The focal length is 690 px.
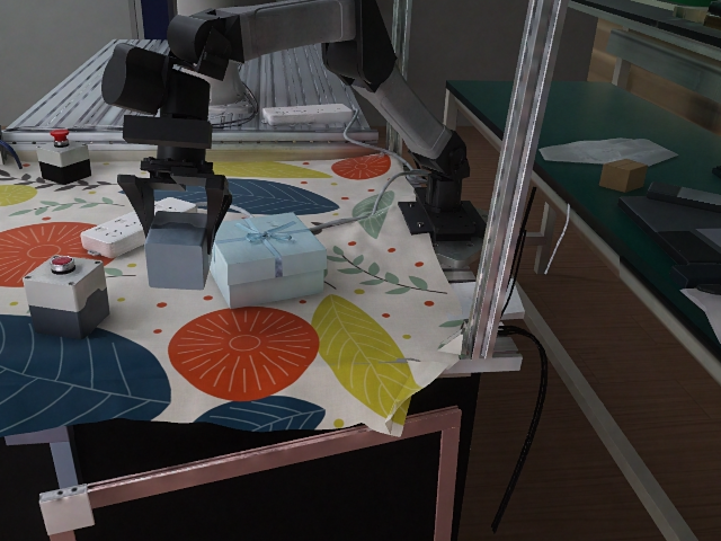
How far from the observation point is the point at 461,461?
1.062m

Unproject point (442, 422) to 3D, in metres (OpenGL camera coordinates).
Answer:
(0.107, -0.199, -0.906)

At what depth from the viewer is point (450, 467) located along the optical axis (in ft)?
3.111

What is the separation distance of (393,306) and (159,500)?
0.411m

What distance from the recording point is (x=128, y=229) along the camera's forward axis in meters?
1.147

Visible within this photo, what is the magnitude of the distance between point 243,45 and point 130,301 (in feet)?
1.333

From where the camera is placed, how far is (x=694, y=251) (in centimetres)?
115.0

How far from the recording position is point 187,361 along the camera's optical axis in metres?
0.871

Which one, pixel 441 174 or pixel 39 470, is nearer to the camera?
pixel 39 470

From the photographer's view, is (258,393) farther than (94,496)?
Yes

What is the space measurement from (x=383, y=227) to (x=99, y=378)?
571mm

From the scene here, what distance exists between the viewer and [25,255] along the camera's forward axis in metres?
1.116

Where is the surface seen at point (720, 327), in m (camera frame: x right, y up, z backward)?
(0.499, -0.079, -0.956)

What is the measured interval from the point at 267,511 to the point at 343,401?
0.559 feet

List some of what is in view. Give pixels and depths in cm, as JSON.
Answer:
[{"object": "red button box", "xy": [53, 165], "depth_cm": 139.0}, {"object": "white power strip", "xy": [116, 237], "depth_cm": 111.8}, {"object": "light blue gift box", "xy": [270, 287], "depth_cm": 99.9}, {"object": "gift box lid", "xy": [291, 245], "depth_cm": 101.3}, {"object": "shut laptop", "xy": [677, 233], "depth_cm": 121.6}]

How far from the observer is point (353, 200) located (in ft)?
4.526

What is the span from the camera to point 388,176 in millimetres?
1495
